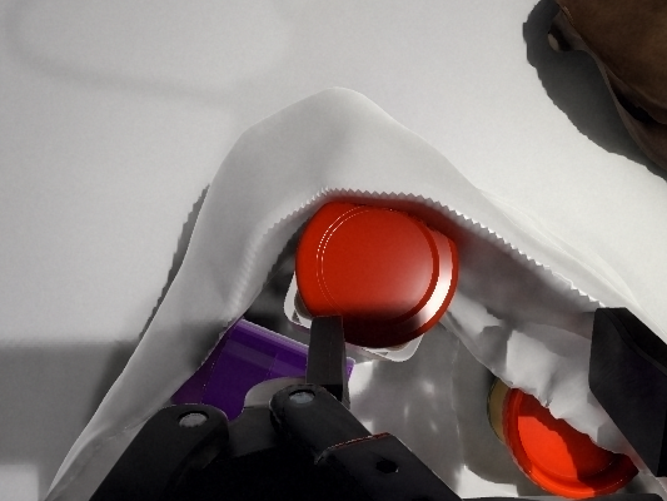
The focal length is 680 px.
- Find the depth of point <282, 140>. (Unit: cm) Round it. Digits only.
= 20
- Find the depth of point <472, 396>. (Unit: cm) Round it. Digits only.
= 28
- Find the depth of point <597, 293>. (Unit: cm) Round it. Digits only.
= 17
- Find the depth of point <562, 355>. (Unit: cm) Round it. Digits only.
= 20
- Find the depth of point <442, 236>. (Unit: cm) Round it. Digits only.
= 18
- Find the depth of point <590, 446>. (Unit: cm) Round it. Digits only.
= 23
